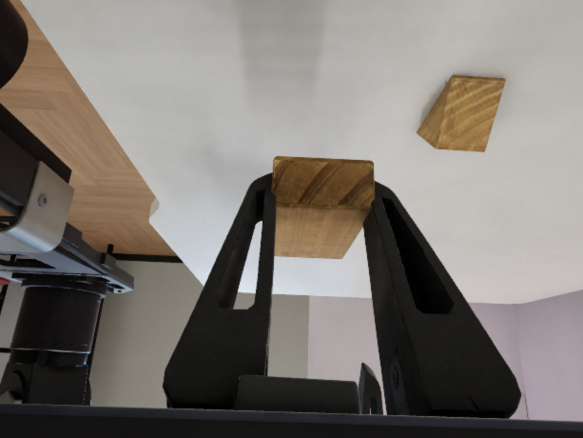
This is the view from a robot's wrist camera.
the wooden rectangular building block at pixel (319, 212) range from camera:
11.7 cm.
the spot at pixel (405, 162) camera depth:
26.0 cm.
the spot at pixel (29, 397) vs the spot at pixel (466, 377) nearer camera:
The spot at pixel (466, 377).
